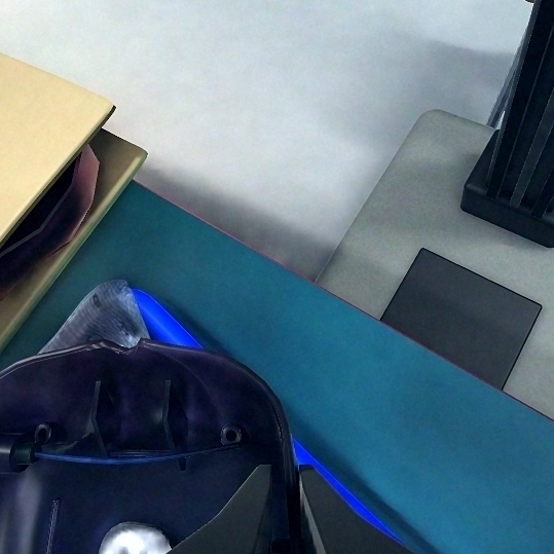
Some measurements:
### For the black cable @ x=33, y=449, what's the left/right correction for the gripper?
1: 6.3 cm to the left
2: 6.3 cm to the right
1

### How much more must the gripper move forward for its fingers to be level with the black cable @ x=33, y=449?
1.6 cm

